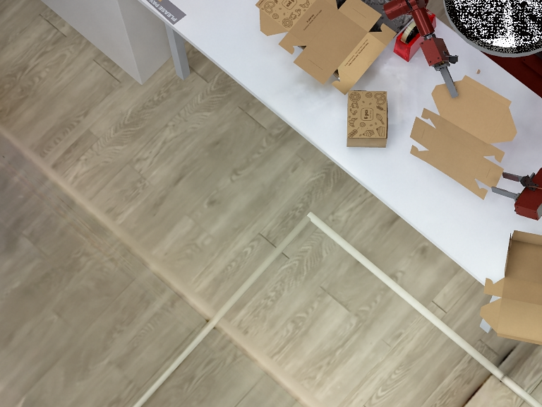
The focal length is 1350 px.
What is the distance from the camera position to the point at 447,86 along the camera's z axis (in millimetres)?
3967

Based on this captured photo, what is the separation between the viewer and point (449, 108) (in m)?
3.98

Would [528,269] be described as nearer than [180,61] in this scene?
Yes

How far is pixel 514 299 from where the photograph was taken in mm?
4090

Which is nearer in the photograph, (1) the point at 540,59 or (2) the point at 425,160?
(2) the point at 425,160

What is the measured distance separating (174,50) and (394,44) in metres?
1.03

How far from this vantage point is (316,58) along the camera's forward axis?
14.183ft

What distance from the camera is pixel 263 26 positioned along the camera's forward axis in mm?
4345

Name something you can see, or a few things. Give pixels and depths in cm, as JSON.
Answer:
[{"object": "closed brown printed box", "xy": [364, 114], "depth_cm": 425.8}, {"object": "unfolded cardboard box", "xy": [452, 134], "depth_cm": 403.1}]

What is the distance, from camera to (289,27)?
434.8cm

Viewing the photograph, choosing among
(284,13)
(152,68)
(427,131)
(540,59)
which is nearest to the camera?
(427,131)

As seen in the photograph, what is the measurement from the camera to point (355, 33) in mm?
4353

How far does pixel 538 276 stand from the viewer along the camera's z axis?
13.560 feet

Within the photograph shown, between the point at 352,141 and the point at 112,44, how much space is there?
51.22 inches

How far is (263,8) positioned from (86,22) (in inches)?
41.72

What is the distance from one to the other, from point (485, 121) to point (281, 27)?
786 millimetres

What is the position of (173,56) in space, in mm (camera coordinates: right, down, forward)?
(-373, -559, 5142)

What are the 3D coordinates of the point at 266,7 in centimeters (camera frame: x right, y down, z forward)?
(-1.5, -63.4, 436.4)
